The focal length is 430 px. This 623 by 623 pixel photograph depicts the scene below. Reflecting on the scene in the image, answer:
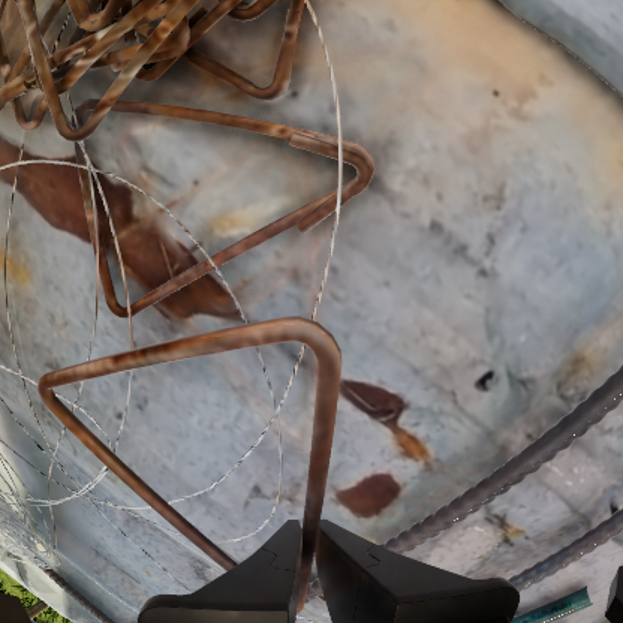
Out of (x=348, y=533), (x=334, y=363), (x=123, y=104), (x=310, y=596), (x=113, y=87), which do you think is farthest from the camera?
(x=310, y=596)

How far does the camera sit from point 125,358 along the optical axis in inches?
4.25

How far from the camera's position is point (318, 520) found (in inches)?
4.63

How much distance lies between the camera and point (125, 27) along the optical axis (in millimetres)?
127

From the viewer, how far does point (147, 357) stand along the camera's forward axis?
0.344 ft

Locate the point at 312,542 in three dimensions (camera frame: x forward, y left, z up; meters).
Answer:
(0.123, -0.001, -0.072)

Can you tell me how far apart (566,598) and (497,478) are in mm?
145

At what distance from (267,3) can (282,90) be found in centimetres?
3.8

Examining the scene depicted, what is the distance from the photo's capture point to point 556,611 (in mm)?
202

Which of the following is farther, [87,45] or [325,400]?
[87,45]

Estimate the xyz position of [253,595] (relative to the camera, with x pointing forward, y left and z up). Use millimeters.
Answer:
(69, 10, -53)

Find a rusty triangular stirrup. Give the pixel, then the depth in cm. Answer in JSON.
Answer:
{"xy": [150, 3], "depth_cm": 12.3}

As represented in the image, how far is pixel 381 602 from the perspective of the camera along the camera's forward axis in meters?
0.07

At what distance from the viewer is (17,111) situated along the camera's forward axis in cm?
16.8

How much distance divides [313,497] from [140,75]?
0.17 metres

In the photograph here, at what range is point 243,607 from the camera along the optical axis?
0.06 metres

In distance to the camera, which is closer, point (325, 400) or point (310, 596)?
point (325, 400)

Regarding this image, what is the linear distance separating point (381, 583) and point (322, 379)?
0.05 metres
